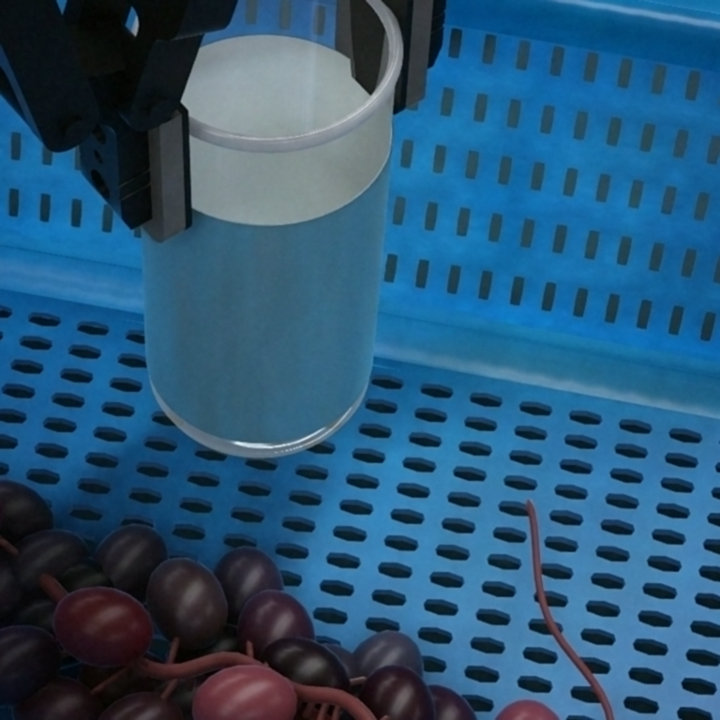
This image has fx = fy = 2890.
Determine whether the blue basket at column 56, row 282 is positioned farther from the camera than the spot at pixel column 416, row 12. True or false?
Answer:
true
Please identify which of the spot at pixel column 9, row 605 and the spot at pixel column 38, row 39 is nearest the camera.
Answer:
the spot at pixel column 38, row 39
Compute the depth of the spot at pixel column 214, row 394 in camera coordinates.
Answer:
approx. 61.0 centimeters
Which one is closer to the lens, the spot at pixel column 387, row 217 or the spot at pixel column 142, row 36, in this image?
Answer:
the spot at pixel column 142, row 36
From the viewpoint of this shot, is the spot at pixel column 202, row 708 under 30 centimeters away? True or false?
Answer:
false
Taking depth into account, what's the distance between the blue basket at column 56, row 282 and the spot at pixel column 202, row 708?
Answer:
approx. 14.9 centimeters
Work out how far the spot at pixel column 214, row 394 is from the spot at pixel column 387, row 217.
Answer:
approx. 8.1 centimeters
